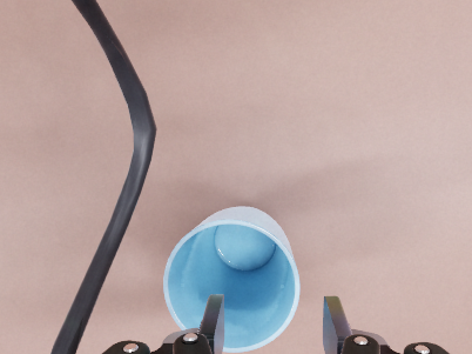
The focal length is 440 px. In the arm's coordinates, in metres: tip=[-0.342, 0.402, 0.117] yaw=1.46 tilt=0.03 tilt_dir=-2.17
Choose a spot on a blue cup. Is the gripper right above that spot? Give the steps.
Blue cup: at (258, 301)
Spot straight below the gripper: (275, 230)
Gap right in the image ≈ -0.011 m
Gap up in the image ≈ -0.040 m
Image right, in the arm's axes = (cos(yaw), sin(yaw)) = (cos(1.46), sin(1.46)) = (0.111, 0.994)
Image up, in the arm's axes = (-sin(yaw), cos(yaw)) = (-0.994, 0.111)
Move = gap right * image right + gap up * image up = -0.011 * (0.111, 0.994) + (-0.040) * (-0.994, 0.111) = (0.039, -0.015) m
New position = tip + move = (-0.342, 0.402) + (0.039, -0.015) = (-0.303, 0.387) m
Length of the move = sqrt(0.039^2 + (-0.015)^2) = 0.042 m
Lined up (within 0.02 m)? 0.042 >= 0.02, so no
